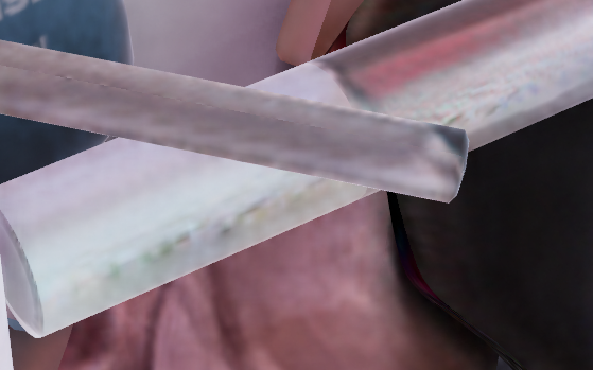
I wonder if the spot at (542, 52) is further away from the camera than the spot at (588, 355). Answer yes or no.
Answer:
no
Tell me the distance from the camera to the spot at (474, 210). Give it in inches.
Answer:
Close to 18.6 inches.
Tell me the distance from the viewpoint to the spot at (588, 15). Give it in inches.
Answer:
15.1 inches or so.
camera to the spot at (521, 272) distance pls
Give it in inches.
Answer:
I'd say 18.5 inches.
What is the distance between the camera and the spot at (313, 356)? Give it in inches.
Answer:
About 18.8 inches.
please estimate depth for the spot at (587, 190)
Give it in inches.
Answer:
18.7 inches from the camera.
